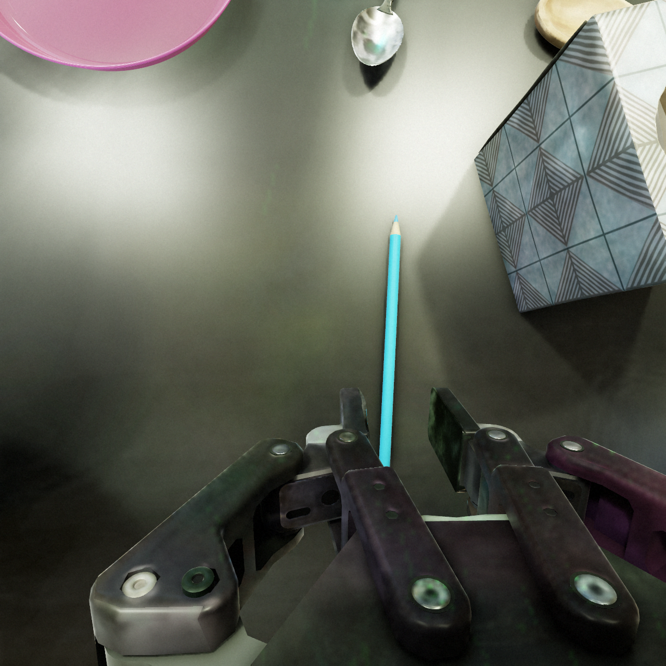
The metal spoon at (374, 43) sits 30.3 cm from the camera.
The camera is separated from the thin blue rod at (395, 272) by 28.9 cm.
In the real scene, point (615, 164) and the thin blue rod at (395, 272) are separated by 13.4 cm, point to point.
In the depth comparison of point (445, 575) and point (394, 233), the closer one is point (445, 575).
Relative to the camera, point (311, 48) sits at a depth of 30.4 cm.
